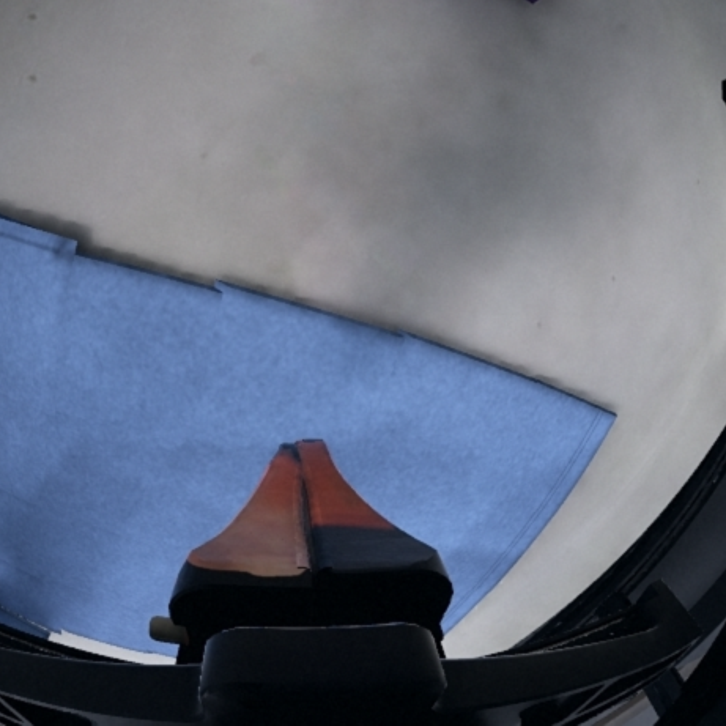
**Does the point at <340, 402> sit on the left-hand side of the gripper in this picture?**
No.

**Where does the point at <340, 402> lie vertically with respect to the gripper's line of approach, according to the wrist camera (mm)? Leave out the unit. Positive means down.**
-1

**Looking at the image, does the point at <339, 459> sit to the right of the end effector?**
Yes.

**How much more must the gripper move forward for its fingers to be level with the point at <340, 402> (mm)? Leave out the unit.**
41

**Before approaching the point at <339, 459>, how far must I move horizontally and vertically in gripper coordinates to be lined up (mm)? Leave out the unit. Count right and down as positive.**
19, 27

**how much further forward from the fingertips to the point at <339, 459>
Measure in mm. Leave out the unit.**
41

